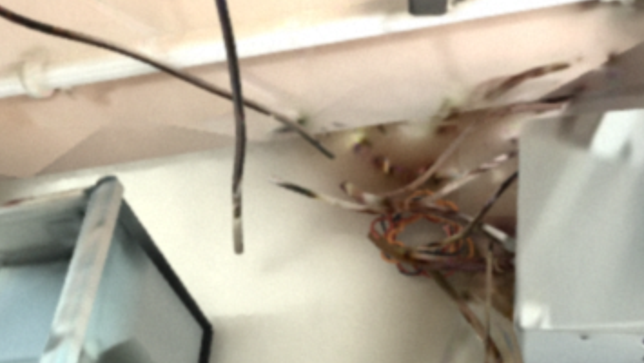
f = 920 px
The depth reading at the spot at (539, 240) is 46.3 cm.
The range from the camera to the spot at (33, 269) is 55.2 cm.
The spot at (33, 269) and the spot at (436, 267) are 23.8 cm apart.
